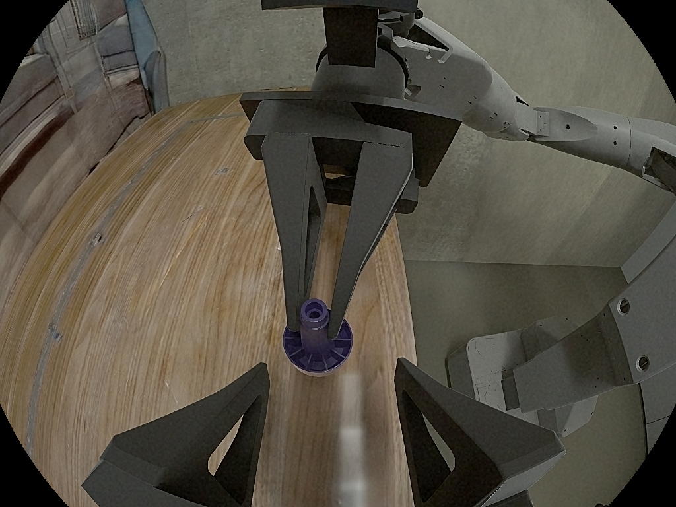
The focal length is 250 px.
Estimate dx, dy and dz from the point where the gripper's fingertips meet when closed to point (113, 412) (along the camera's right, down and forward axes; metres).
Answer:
(-0.220, 0.104, 0.041)

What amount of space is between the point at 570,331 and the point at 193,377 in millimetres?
1138

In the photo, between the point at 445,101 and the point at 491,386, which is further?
the point at 491,386

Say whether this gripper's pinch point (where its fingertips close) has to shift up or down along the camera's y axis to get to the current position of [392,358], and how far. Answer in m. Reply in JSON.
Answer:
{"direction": "down", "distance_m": 0.037}

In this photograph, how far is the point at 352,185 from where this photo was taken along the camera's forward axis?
134 millimetres

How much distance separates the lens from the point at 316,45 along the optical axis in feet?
1.88

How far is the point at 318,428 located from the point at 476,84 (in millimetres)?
352

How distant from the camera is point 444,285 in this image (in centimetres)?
126.0

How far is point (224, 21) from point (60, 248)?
0.74 meters

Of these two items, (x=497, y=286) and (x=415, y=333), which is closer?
(x=415, y=333)

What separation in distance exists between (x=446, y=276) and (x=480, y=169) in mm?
626

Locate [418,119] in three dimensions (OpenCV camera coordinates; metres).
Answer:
(0.035, -0.059, 0.097)

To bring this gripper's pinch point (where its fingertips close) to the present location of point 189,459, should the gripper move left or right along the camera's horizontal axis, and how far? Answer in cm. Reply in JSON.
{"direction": "left", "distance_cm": 3.1}

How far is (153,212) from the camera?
31.8cm

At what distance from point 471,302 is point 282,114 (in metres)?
1.35

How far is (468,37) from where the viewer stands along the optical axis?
19.65 inches

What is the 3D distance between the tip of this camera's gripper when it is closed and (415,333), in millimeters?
1105

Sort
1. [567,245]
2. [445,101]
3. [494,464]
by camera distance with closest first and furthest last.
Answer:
[494,464] → [445,101] → [567,245]

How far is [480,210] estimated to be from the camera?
3.424 ft

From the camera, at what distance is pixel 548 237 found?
3.734 feet

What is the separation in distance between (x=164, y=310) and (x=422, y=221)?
1.09 metres

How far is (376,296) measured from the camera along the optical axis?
0.24 m

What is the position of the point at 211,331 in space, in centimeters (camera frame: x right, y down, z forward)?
(-12.0, 7.4, 21.4)

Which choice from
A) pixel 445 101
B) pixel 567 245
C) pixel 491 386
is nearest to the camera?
pixel 445 101

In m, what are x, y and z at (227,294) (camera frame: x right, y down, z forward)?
(-0.112, 0.042, 0.239)

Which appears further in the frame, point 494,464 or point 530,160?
point 530,160

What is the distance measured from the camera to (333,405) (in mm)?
179
